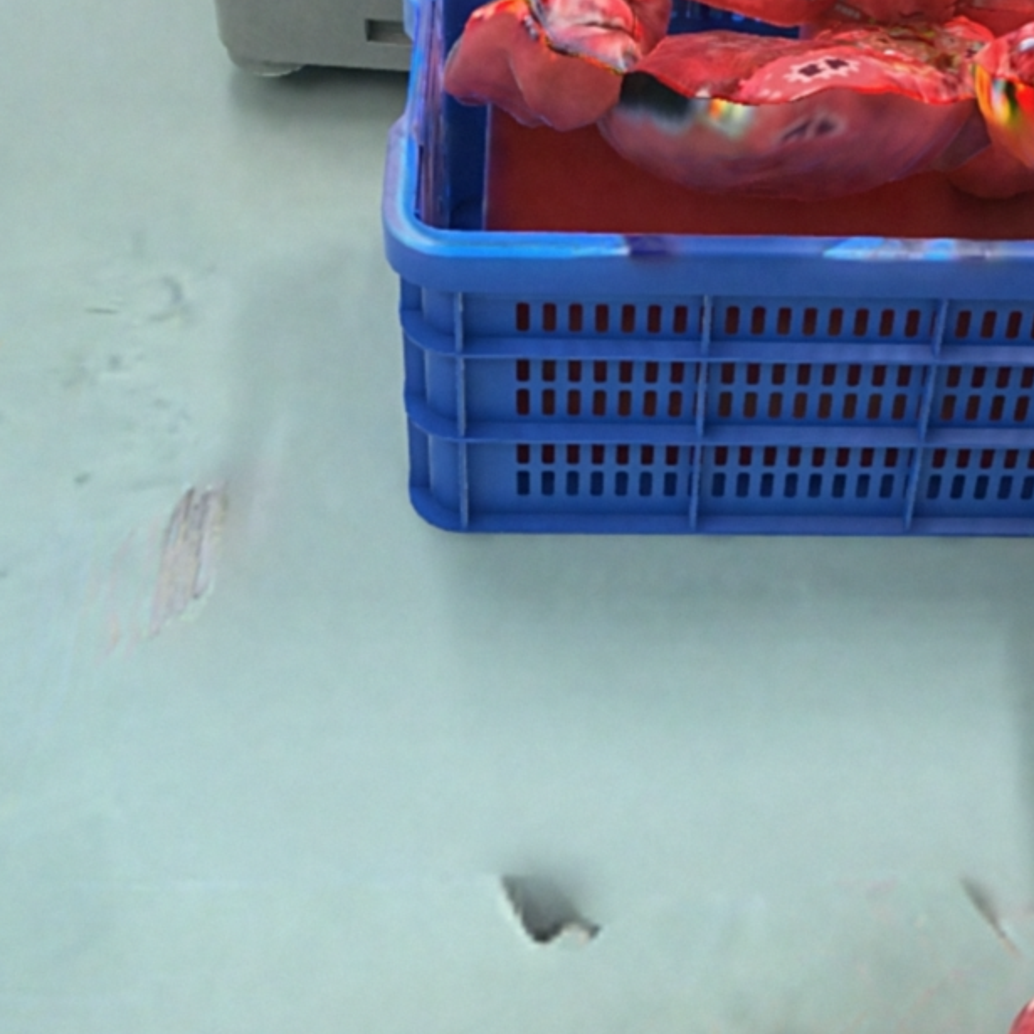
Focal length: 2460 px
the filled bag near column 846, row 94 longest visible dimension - 0.26 m
